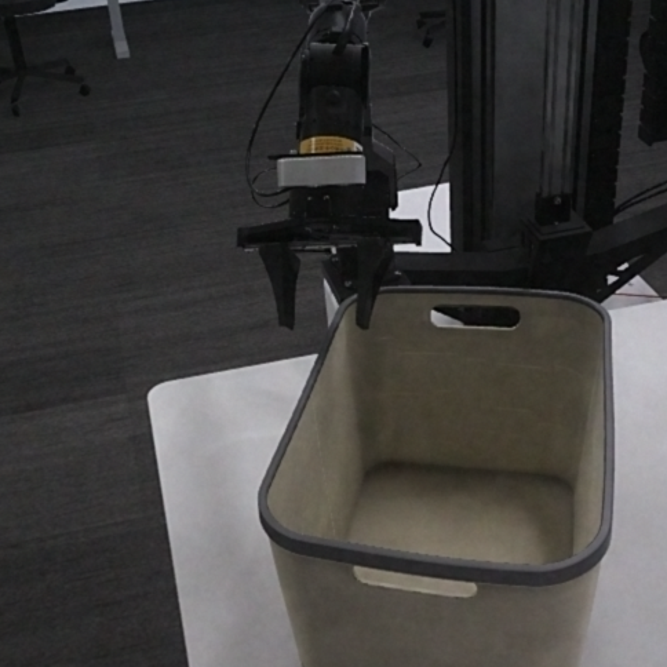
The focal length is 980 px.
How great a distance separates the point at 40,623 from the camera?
1.887 metres

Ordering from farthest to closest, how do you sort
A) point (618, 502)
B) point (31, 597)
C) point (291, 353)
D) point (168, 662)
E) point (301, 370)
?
point (291, 353), point (31, 597), point (168, 662), point (301, 370), point (618, 502)

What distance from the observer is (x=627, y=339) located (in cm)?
125.5

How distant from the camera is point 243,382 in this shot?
1.225 m

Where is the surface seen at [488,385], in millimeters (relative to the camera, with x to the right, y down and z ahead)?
(156, 52, 994)

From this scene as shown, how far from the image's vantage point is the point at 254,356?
105.28 inches

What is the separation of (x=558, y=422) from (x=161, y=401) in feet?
1.587

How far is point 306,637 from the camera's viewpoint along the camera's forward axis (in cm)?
75.2

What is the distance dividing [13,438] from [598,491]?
1936mm

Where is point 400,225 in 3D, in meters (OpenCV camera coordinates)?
(0.057, -0.092, 0.846)

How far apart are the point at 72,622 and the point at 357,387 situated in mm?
1152

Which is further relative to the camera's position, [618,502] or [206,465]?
[206,465]

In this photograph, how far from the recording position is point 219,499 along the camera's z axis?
40.79 inches

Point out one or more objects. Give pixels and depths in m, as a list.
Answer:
- beige bin [465,522]: 0.976 m

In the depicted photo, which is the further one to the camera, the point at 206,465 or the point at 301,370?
the point at 301,370

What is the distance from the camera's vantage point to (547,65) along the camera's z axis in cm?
130.2

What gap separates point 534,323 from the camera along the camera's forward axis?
0.951 meters

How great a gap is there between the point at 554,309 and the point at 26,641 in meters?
1.356
